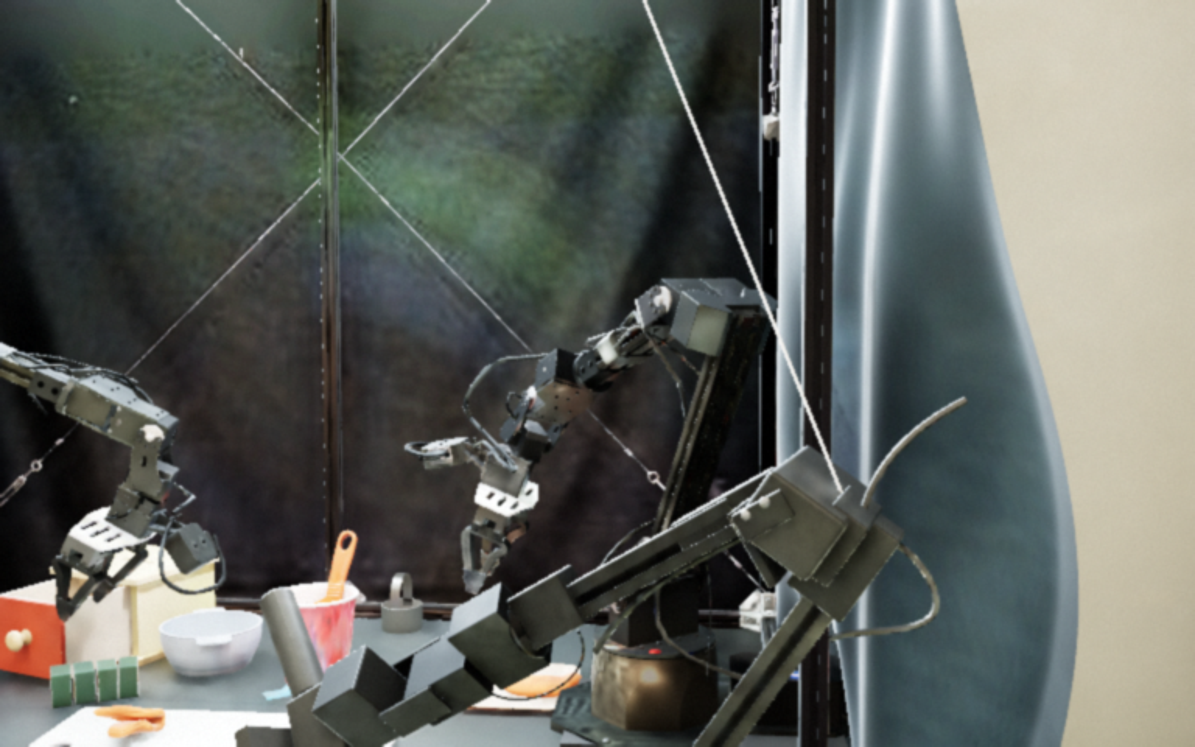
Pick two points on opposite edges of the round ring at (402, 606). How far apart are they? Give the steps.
Actual size ≈ 8.0 cm
Edges: (402, 572), (402, 633)
Size in pixels = 633 − 572 = 61 px
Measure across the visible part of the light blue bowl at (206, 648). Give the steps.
Actual size ≈ 11.4 cm
Edges: (160, 642), (259, 642)
Size in pixels = 259 − 160 = 99 px
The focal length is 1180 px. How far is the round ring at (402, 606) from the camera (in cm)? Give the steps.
Depth = focal length × actual size / size in pixels = 1180 × 8.0 / 61 = 154.8 cm
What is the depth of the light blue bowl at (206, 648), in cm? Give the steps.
Depth = focal length × actual size / size in pixels = 1180 × 11.4 / 99 = 135.9 cm
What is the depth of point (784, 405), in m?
1.392
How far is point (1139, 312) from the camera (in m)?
2.281
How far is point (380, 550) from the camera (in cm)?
167.3
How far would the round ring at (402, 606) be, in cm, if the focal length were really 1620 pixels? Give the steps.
Depth = focal length × actual size / size in pixels = 1620 × 8.0 / 61 = 212.5 cm
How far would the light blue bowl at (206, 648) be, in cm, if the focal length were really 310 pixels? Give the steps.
Depth = focal length × actual size / size in pixels = 310 × 11.4 / 99 = 35.7 cm
